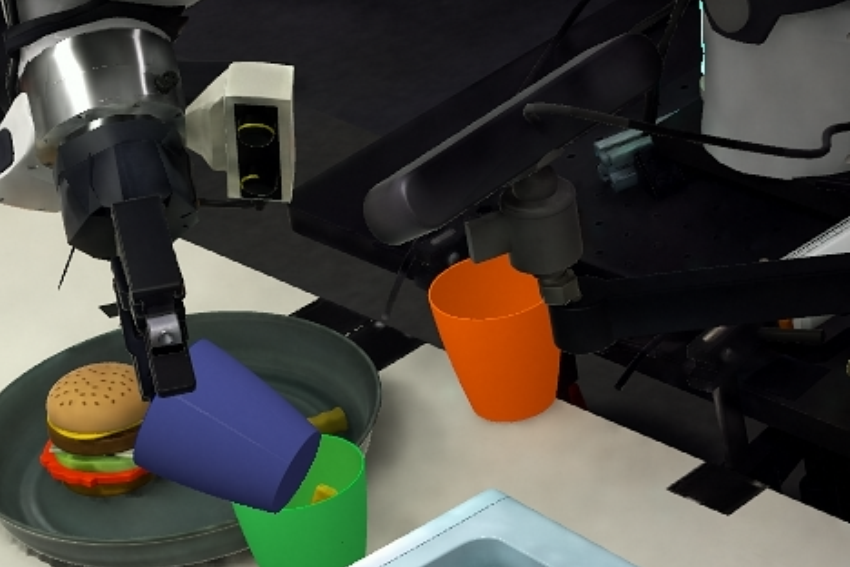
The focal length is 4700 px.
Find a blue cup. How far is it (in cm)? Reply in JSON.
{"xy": [186, 435], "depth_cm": 248.1}
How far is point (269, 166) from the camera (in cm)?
260.4
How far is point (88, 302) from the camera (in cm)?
298.1
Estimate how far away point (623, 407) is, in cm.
424.8
